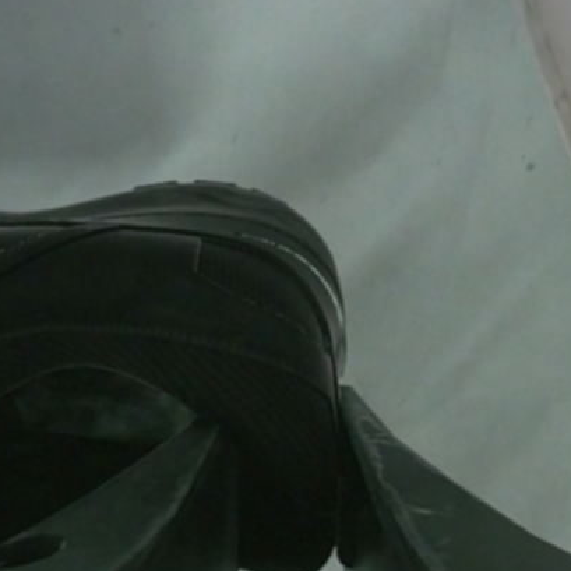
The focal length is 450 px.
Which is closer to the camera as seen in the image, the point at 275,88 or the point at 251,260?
the point at 251,260

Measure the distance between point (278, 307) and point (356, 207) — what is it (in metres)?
0.211

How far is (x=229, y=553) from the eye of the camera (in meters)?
0.090

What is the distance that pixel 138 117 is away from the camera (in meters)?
0.241

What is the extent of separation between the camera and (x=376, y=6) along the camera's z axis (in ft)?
0.884

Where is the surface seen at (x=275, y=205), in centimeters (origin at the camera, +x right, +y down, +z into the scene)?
(-0.3, -2.7, 15.4)

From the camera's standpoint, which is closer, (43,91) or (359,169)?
(43,91)

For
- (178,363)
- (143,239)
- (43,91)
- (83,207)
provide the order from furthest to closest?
1. (43,91)
2. (83,207)
3. (143,239)
4. (178,363)

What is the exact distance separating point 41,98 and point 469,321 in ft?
1.097

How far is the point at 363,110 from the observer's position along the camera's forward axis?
286 mm

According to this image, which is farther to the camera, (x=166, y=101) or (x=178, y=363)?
(x=166, y=101)

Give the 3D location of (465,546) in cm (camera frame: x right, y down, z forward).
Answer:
(1.8, 2.6, 4.5)

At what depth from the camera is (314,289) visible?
131 millimetres

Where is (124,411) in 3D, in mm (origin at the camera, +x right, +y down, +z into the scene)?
(-54, 42, 155)

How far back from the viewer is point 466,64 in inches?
11.93

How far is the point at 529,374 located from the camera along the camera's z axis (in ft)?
1.397

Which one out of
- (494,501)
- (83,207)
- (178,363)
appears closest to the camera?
(178,363)

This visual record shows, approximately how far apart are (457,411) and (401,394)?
0.070 metres

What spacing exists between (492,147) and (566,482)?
406 mm

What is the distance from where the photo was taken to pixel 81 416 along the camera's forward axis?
15.6cm

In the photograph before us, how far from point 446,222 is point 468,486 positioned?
0.273 metres

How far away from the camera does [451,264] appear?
0.350 m

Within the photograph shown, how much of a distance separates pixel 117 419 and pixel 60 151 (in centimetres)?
14.8
